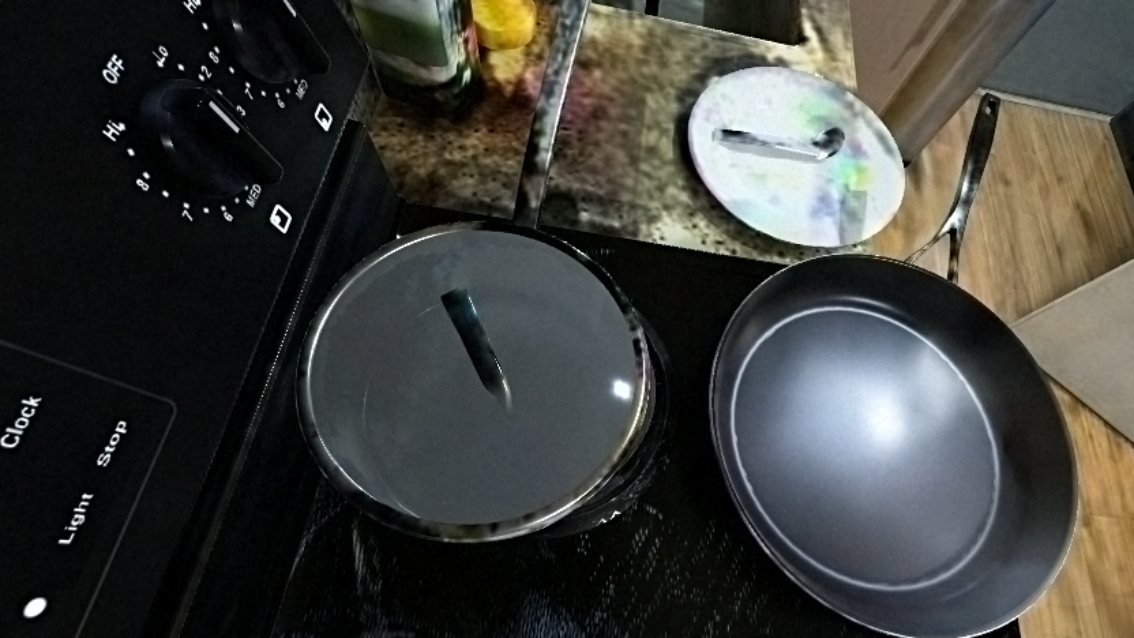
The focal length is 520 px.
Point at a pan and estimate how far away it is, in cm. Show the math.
Position in the image: (926, 462)
Edges: (710, 422), (1030, 354)
Size in the image = sqrt((1030 - 710)**2 + (422 - 354)**2) = 327 px
Actual size ~ 29.9 cm
Distance = focal length * actual size / size in the image = 520 * 29.9 / 327 = 47.5 cm
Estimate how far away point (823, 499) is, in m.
0.428
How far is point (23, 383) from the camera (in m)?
0.173
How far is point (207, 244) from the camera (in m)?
0.235
